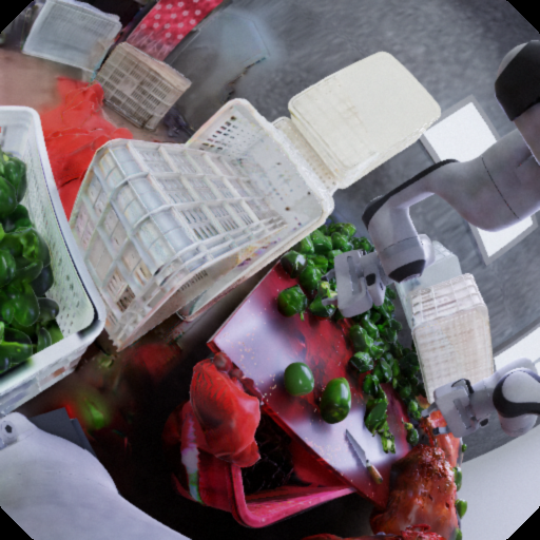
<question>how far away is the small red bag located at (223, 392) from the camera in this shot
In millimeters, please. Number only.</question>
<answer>317</answer>
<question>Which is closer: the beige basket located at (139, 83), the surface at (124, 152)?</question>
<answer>surface at (124, 152)</answer>
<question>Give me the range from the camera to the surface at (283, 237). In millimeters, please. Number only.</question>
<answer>817</answer>
